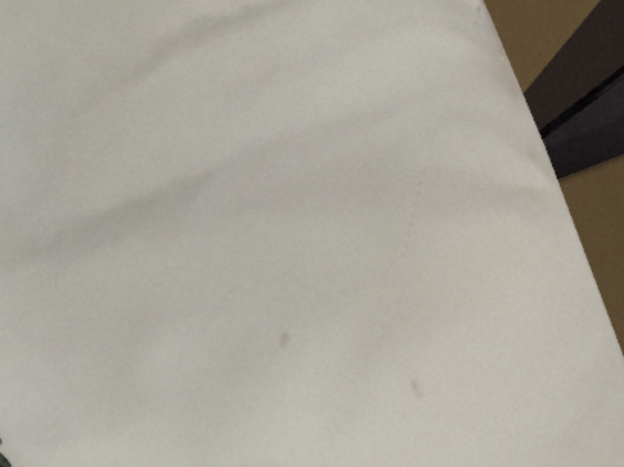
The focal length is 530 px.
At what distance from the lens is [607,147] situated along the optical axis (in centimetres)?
66.9

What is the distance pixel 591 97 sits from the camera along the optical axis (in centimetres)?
75.7

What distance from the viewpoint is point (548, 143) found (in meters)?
0.66

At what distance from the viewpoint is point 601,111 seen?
0.67 m

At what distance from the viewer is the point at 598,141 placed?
668 millimetres

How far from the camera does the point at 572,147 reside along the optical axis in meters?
0.67
